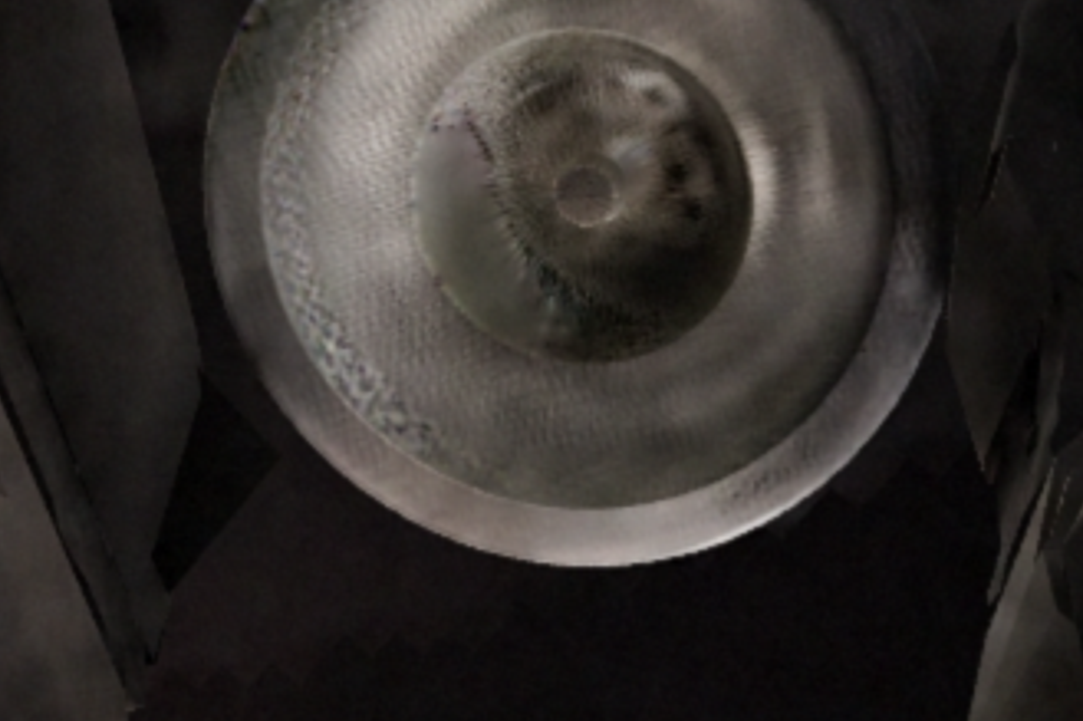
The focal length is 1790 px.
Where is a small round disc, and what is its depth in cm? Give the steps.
Position in the image: (548, 77)
Edges: (204, 194), (957, 194)
Size in the image = 957 − 204 = 753 px
Physical size ≈ 5.5 cm
Distance from the camera = focal length × physical size ÷ size in the image = 1790 × 5.5 ÷ 753 = 13.1 cm
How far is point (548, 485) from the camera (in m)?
0.135
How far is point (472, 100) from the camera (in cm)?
14.0
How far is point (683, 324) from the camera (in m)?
0.138
